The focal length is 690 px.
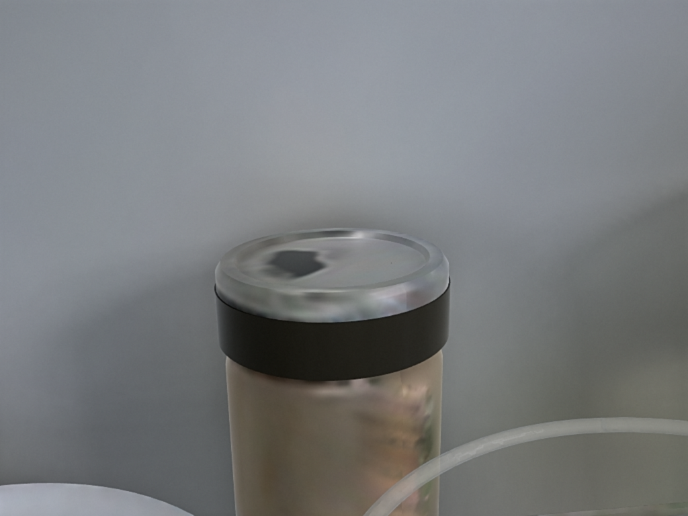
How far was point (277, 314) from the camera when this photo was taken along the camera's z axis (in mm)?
144

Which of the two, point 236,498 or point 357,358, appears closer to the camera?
point 357,358

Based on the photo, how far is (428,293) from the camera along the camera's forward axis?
0.151 metres

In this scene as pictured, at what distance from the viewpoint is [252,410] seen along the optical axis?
15.7 centimetres

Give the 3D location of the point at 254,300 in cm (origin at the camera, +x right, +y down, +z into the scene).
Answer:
(-1.9, 0.9, 14.6)

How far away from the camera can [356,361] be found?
145mm

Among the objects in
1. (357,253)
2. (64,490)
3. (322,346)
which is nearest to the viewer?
(322,346)

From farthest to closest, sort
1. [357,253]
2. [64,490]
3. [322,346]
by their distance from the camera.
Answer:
[64,490]
[357,253]
[322,346]

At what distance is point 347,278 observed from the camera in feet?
0.505

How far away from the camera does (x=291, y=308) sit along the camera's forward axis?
0.468ft

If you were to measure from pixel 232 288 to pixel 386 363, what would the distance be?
0.037 m

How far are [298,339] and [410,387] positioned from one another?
0.030m

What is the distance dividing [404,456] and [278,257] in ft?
0.185

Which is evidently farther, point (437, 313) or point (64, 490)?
point (64, 490)

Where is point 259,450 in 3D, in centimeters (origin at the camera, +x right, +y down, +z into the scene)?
(-2.0, 4.5, 15.9)

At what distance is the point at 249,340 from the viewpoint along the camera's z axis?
150 millimetres

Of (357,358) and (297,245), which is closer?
(357,358)

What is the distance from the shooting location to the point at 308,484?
0.155 metres

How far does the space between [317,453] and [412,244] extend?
0.193 feet

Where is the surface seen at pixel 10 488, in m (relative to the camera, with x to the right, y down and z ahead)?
(-0.094, 0.065, 0.192)

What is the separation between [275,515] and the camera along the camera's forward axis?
0.161 meters

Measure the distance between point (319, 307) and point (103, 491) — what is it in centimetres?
9.6
